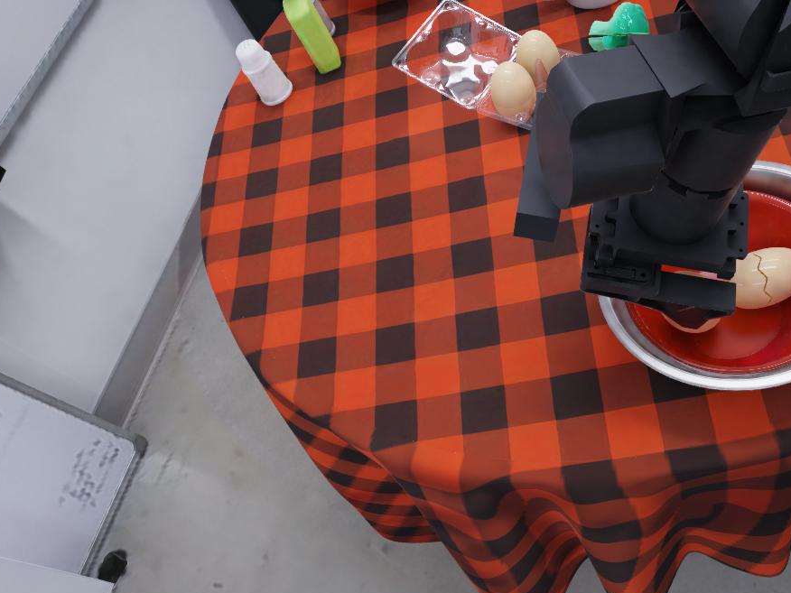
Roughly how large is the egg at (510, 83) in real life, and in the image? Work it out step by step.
Physical size ~ 5.0 cm
Endpoints: (503, 62), (519, 112)
Apparent size = sqrt((519 - 503)**2 + (112 - 62)**2) = 52 px
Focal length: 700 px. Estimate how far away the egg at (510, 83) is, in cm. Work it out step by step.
Distance = focal length * physical size / apparent size = 700 * 5.0 / 52 = 67.3 cm
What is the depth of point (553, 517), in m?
0.67
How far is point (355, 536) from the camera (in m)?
1.39
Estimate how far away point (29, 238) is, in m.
1.41
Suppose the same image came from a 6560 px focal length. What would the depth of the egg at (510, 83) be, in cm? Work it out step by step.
Distance = focal length * physical size / apparent size = 6560 * 5.0 / 52 = 630.8 cm
